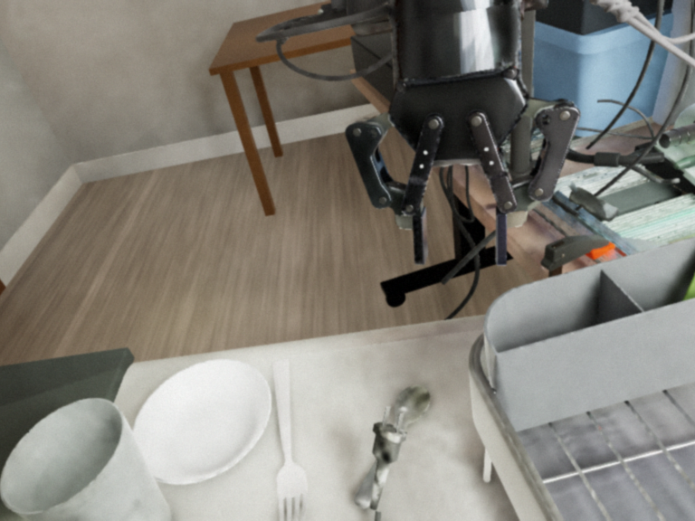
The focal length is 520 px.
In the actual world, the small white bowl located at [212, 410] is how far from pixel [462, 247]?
approx. 55.2 inches

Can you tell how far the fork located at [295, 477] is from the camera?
approx. 17.8 inches

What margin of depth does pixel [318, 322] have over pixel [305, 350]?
approx. 52.8 inches

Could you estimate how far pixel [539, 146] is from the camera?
approx. 36.8 inches

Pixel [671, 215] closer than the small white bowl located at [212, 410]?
no

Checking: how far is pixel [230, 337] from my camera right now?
approx. 76.0 inches

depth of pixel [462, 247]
approx. 71.0 inches

